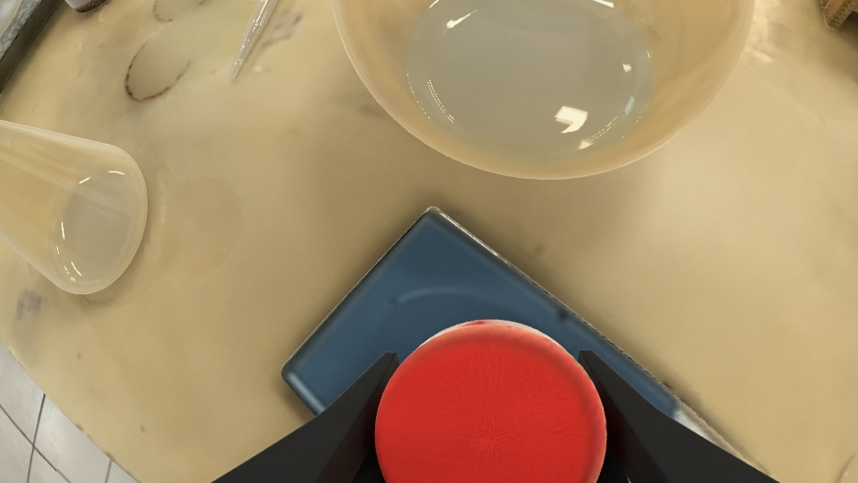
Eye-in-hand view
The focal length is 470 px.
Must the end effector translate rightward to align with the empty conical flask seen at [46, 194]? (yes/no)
No.
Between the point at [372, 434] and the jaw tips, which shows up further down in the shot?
The point at [372, 434].
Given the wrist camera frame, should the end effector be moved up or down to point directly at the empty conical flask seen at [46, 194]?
Up.
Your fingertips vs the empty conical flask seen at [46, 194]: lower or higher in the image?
Lower.
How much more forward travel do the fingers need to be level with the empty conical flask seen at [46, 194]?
0.018 metres.
